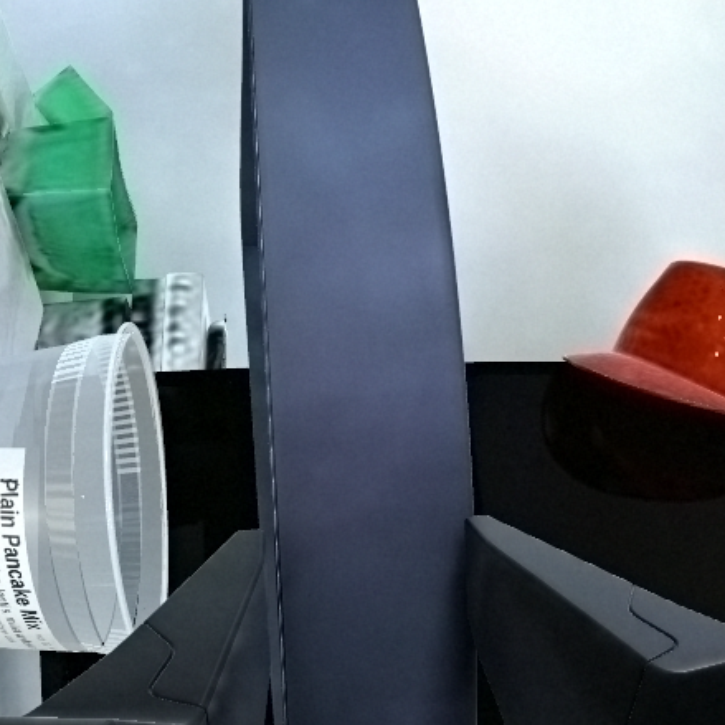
**Question:** Along the viewing direction, how far away is the green container seen at (60, 232)? Write numbers in words.
**Answer:** forty-eight centimetres

**Question:** Would you say the clear plastic container seen at (37, 549) is behind the spot at pixel (445, 697), depth-wise, from the camera's view? Reply YES or NO.
**Answer:** YES

**Question:** I want to know how far the spot at pixel (521, 189) is from the camera. Write numbers in words.
**Answer:** eighty-two centimetres

**Question:** Give me the depth of the spot at pixel (559, 56). Write numbers in words.
**Answer:** ninety-two centimetres

**Question:** How far off is the spot at pixel (507, 658) from whoever took this picture? Write numbers in words.
**Answer:** nine centimetres

